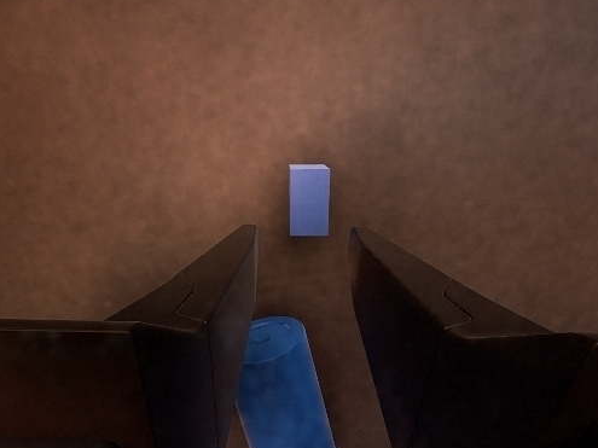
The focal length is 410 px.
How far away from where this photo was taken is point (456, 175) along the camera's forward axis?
0.157 m

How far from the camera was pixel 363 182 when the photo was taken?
0.155 m

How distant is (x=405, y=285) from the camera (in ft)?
0.240

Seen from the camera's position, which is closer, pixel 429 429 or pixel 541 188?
pixel 429 429

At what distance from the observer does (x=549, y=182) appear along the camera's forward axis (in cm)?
15.9

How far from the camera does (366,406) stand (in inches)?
6.99

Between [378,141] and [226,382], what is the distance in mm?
107

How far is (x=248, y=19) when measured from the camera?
141 mm

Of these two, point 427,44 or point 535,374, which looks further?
point 427,44

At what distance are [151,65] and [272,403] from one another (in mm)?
124

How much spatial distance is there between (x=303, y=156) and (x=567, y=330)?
5.08 inches

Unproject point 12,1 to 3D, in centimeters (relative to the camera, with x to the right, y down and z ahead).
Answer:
(-9.7, -7.5, 13.5)

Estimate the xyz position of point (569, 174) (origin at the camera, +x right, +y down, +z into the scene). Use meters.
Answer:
(0.098, -0.018, 0.159)

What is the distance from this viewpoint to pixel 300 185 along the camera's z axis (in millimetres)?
127

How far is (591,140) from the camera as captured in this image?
157 millimetres

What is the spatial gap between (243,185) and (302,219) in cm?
3.5

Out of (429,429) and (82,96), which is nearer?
(429,429)
